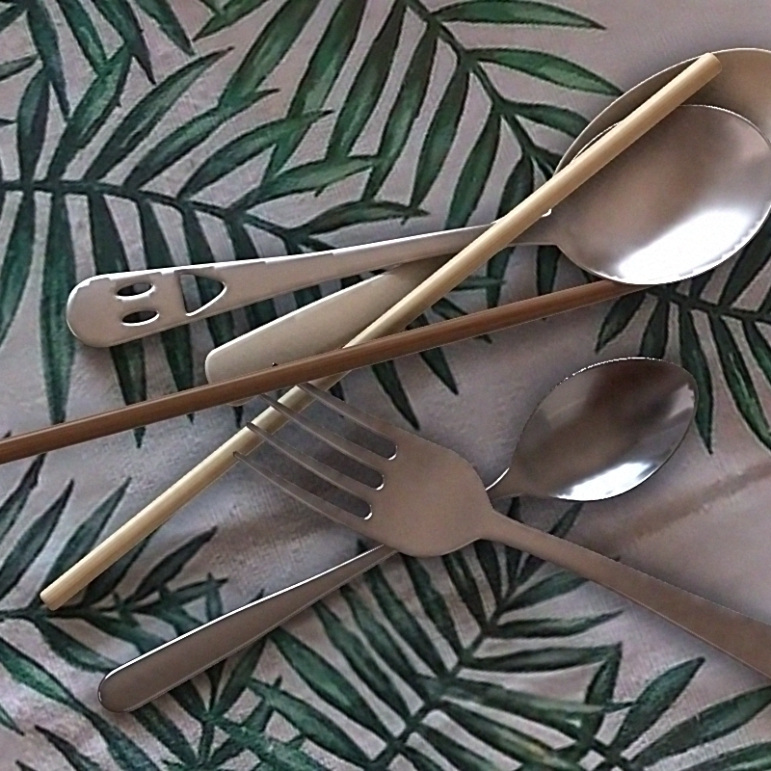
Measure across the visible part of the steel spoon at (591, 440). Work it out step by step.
Actual size ≈ 3.2 cm
Edge pixels: (590, 366), (592, 502)
Apparent size = √((592 - 590)² + (502 - 366)²) = 136 px
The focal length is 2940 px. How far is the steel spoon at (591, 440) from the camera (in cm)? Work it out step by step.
Distance from the camera = focal length × actual size / apparent size = 2940 × 3.2 / 136 = 69.2 cm
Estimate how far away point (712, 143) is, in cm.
70.4
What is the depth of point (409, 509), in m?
0.692
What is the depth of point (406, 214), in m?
0.714
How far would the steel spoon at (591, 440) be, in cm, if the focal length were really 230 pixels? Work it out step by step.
Distance from the camera = focal length × actual size / apparent size = 230 × 3.2 / 136 = 5.4 cm
